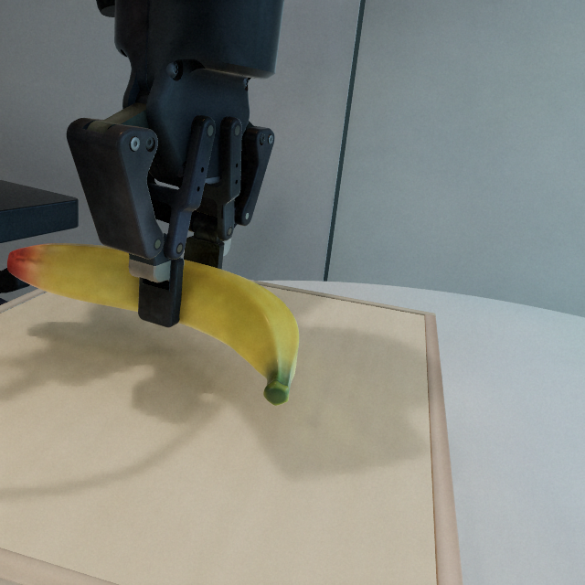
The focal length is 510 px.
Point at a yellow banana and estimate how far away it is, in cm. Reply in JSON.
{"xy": [271, 324], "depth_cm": 23.9}
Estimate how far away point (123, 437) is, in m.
0.219
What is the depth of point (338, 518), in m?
0.189
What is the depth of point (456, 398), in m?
0.390
